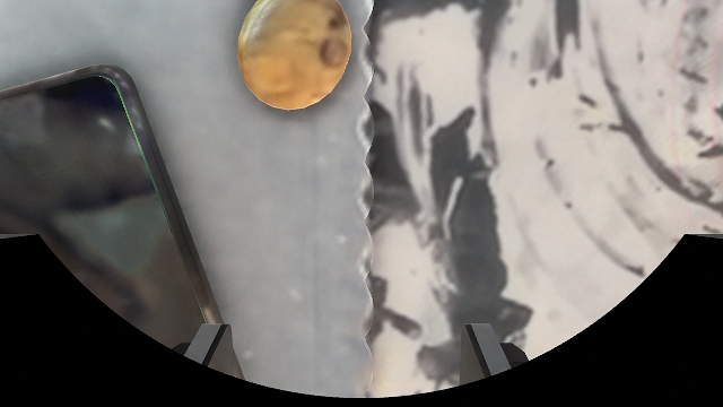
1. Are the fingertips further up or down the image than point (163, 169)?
down
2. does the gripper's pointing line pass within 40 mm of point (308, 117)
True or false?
false
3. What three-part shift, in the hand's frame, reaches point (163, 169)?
left by 67 mm, up by 35 mm, forward by 77 mm
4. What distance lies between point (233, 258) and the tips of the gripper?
94 mm
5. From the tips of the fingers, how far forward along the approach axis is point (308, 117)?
84 mm
